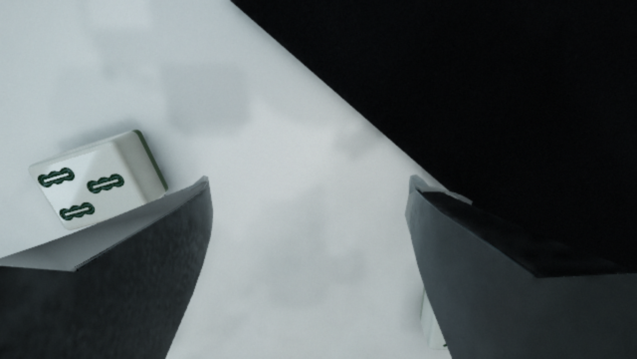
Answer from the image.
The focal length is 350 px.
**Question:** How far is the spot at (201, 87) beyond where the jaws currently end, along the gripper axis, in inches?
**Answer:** 2.5in ahead.

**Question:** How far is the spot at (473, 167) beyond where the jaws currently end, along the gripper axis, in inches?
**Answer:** 2.0in ahead.

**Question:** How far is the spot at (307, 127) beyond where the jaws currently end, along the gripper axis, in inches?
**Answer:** 2.3in ahead.

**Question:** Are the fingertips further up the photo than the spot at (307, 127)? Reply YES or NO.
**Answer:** NO.

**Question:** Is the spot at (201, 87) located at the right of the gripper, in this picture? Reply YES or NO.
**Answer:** NO

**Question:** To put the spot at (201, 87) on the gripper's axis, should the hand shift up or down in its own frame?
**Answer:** Move up.

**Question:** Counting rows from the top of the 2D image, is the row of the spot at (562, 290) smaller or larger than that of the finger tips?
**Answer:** The row number is larger for the spot at (562, 290).

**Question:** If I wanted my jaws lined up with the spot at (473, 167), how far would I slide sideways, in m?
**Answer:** About 0.071m to the right.

